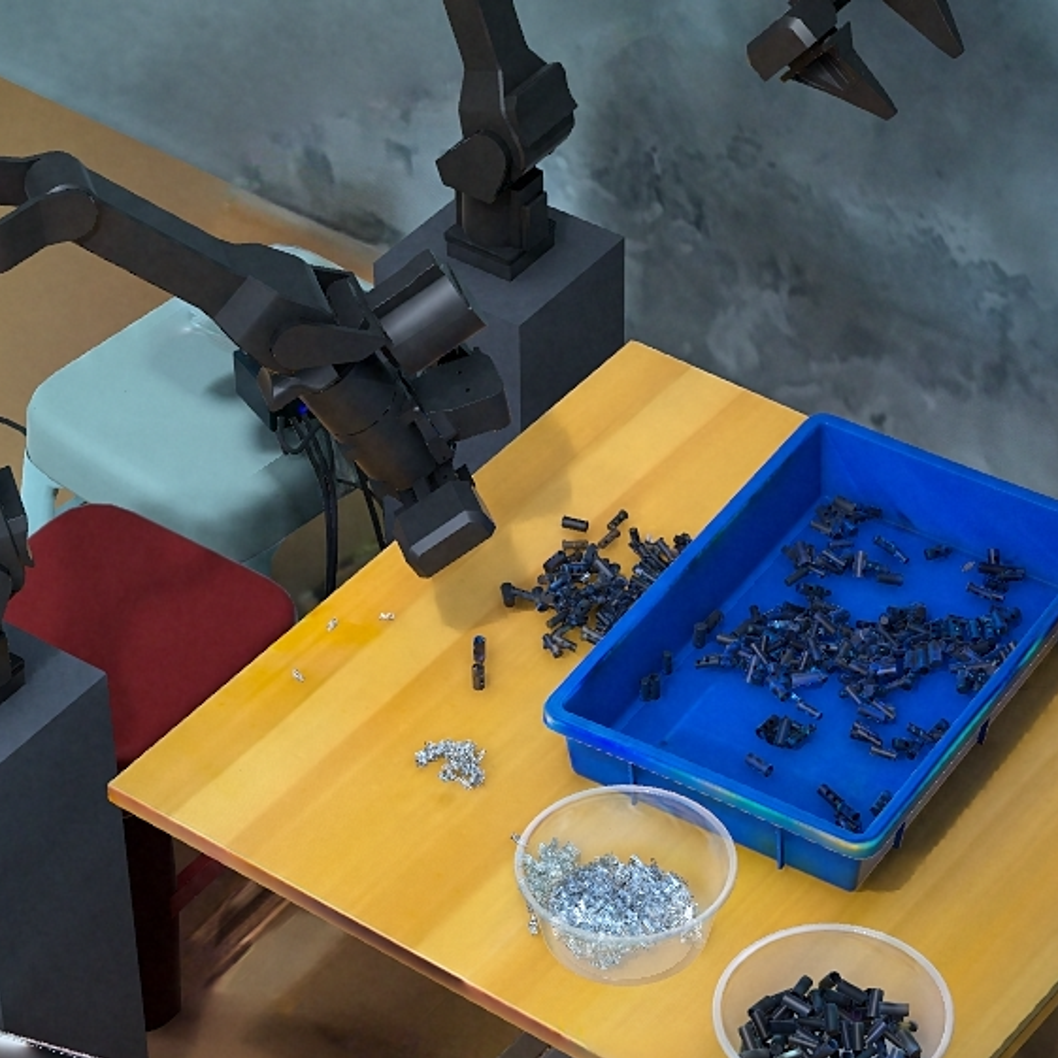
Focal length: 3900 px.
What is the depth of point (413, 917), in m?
2.484
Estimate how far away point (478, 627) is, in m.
2.692
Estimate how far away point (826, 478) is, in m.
2.771
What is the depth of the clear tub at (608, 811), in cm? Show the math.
Physical size ≈ 13.5 cm
Edge pixels: (539, 925), (729, 833)
Apparent size = √((729 - 539)² + (925 - 833)²) = 211 px
Distance = focal length · physical size / apparent size = 3900 · 13.5 / 211 = 249.5 cm
